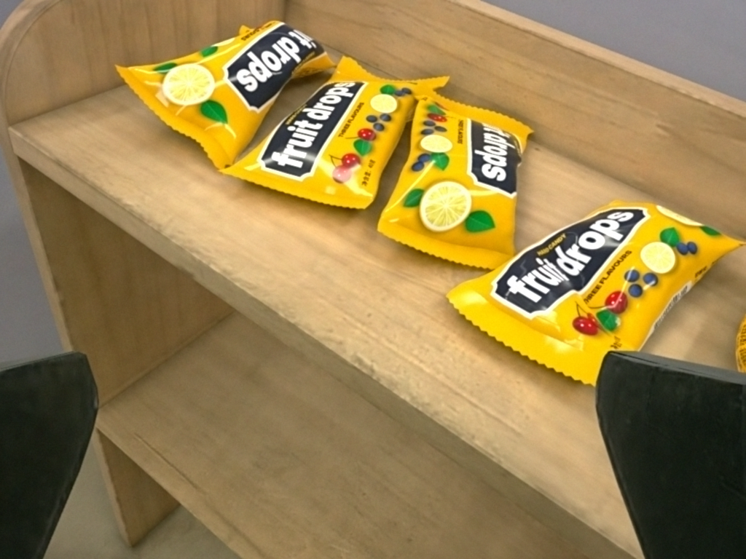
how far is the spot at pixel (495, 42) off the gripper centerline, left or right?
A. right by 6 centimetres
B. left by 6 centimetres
A. right by 6 centimetres
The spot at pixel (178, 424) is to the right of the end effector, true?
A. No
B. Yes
A. No
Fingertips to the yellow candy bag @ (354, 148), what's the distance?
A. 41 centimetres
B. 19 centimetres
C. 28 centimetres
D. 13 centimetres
B. 19 centimetres
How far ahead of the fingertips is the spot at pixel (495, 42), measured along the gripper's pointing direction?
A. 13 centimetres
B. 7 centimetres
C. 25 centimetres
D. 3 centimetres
C. 25 centimetres
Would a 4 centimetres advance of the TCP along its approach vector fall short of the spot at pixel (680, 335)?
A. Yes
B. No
A. Yes
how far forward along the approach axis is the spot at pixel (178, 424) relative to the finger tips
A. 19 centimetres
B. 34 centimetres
A. 19 centimetres
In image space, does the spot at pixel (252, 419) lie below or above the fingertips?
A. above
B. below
B. below
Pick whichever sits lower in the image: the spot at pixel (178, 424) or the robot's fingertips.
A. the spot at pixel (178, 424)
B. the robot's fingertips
A. the spot at pixel (178, 424)
